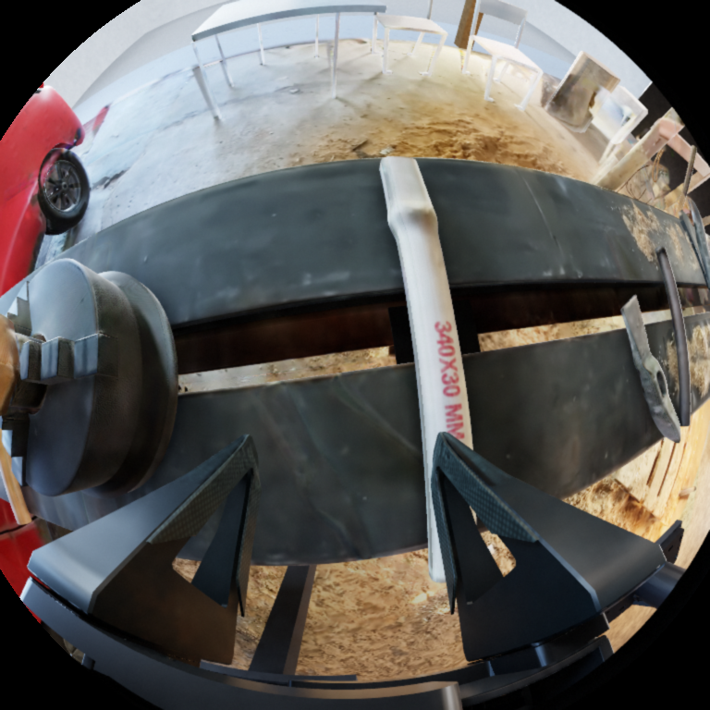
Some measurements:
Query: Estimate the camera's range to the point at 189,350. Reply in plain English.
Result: Approximately 16.7 in.
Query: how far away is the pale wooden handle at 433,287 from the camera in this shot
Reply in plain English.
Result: It's roughly 7.1 in from the lens.
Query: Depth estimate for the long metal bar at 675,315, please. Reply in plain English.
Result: The depth is 8.0 in.
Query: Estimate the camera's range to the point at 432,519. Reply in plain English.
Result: Around 6.4 in.
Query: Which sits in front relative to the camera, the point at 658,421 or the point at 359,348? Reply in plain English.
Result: It's the point at 658,421.
